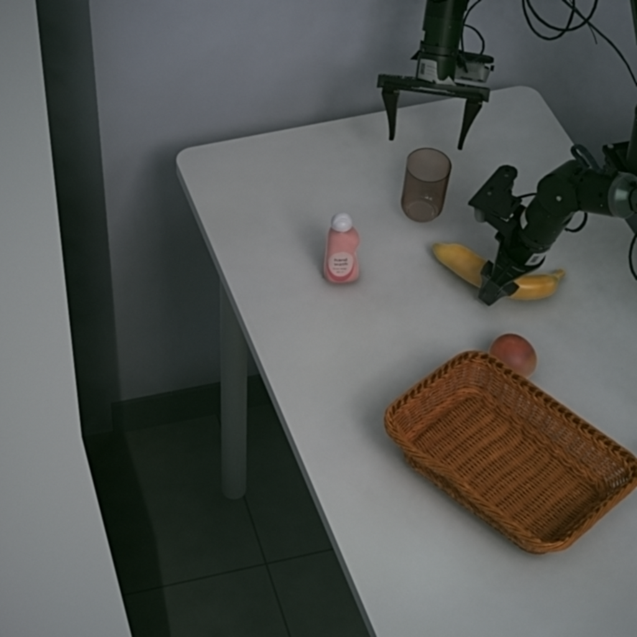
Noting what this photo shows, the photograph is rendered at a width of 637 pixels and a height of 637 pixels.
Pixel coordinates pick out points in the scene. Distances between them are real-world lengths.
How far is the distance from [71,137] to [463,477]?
89.1 centimetres

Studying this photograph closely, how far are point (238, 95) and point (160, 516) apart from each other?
0.809 metres

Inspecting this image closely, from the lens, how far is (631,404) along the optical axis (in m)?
2.167

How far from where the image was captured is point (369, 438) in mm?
2110

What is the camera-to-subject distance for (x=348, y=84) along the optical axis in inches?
103.41

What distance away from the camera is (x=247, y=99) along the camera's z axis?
2.589 m

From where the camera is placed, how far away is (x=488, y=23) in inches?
103.18

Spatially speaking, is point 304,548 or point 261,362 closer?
point 261,362

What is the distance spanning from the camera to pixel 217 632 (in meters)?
2.774

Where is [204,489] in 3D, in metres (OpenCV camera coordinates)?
(-0.207, 0.312, 2.983)

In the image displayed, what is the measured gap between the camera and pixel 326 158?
97.90 inches

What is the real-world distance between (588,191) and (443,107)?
1.891 ft

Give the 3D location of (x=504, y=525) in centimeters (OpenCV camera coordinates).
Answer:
(22.1, 24.5, 193.9)

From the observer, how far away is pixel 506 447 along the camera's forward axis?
6.843 feet

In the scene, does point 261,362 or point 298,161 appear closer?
point 261,362

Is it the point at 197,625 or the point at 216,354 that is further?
the point at 216,354

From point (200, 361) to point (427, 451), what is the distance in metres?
0.993
